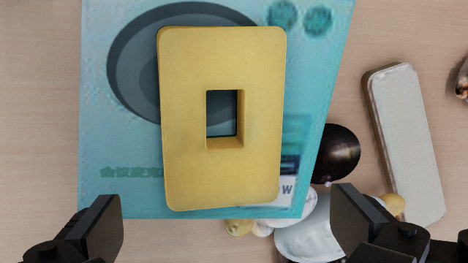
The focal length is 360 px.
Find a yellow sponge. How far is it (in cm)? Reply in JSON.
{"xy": [200, 66], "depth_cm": 18.0}
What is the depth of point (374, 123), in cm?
33.9
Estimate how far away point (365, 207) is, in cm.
12.0
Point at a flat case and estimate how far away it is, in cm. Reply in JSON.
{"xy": [398, 153], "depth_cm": 34.2}
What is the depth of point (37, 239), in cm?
31.5
